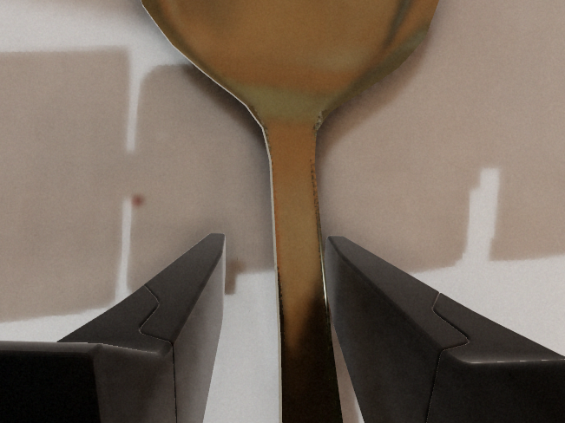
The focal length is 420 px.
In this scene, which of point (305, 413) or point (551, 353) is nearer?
point (551, 353)

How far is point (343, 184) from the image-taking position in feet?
0.428

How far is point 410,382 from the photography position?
6.8 cm

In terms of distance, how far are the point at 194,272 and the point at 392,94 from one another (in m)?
0.088

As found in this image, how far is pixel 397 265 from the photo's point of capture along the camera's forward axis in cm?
13.8

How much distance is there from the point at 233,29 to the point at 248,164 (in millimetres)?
39

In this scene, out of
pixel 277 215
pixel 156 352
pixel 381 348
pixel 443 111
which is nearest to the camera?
pixel 156 352

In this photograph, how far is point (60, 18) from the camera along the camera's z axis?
10.3 cm

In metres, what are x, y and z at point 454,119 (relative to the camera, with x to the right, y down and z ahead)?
(0.054, -0.030, 0.139)

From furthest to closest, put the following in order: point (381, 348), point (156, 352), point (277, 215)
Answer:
point (277, 215) → point (381, 348) → point (156, 352)

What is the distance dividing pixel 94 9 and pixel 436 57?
10.5cm

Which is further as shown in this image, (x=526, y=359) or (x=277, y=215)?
(x=277, y=215)

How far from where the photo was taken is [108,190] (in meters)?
0.112

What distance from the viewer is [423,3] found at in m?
0.124

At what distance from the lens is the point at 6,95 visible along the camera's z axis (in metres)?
0.101

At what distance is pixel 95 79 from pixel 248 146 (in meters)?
0.048

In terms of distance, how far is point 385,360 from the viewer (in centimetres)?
7.5

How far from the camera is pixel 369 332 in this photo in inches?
3.20

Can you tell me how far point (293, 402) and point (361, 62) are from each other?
0.306 feet

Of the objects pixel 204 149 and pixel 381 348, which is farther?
pixel 204 149

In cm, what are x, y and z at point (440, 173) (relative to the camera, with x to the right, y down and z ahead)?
(4.9, -1.3, 13.9)

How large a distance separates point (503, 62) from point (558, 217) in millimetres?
55

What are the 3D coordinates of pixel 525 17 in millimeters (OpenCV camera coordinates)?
(79, -65, 142)
